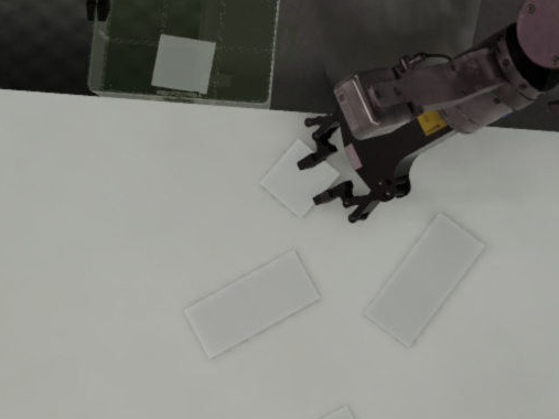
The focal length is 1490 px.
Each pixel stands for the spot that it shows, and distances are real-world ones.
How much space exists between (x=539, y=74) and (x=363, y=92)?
14.9 cm

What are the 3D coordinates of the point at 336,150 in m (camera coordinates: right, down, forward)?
(0.047, -0.048, 1.214)

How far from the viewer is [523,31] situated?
1.049 metres

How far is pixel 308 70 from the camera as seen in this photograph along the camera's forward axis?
5.781 feet

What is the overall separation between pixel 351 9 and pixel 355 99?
282mm

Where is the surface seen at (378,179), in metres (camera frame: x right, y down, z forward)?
(0.078, -0.024, 1.174)

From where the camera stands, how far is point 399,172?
1.173 meters

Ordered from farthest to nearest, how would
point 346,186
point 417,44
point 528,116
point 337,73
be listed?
point 528,116 > point 337,73 > point 417,44 > point 346,186

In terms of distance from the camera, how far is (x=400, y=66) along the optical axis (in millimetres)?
1029

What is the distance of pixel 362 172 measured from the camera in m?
1.183

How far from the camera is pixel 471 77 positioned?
106.0 centimetres

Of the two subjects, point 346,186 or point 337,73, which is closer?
point 346,186

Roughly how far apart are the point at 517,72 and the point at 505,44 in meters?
0.022

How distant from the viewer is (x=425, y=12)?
1258 millimetres

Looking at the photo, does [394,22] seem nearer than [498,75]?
No

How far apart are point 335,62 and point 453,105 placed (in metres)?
0.486

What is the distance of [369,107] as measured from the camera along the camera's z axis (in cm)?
99.9
